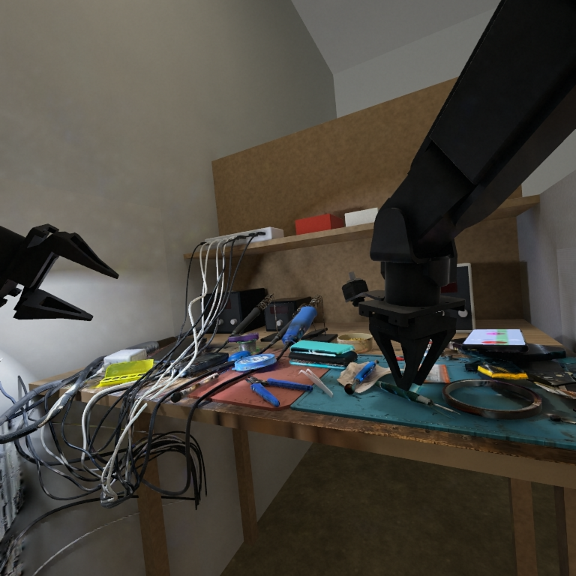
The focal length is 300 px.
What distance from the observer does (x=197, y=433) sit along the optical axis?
964mm

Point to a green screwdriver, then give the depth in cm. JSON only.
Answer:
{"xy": [403, 394], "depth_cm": 34.2}

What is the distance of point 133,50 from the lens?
851mm

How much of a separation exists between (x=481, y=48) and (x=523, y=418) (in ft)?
1.000

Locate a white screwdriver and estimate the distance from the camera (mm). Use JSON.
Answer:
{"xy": [178, 397], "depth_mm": 396}

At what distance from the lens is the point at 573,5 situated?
0.503 feet

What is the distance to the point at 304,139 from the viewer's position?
0.949 metres

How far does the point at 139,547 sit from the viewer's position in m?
0.763

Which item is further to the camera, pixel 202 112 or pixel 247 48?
pixel 247 48

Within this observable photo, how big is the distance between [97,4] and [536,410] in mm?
1212

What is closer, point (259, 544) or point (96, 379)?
point (96, 379)

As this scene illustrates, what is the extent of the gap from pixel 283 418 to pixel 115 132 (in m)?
0.844

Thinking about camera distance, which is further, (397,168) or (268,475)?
(268,475)

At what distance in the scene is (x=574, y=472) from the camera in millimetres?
218

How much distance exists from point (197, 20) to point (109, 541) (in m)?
1.642

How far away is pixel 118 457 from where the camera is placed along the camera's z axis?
2.402 ft

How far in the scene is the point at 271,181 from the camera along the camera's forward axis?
1.012 meters

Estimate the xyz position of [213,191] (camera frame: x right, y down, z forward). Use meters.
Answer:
(-0.280, -0.361, 1.118)

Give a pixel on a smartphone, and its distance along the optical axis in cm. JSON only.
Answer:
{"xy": [515, 337], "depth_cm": 42.8}

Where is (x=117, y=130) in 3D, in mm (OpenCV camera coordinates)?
(-452, -418, 790)
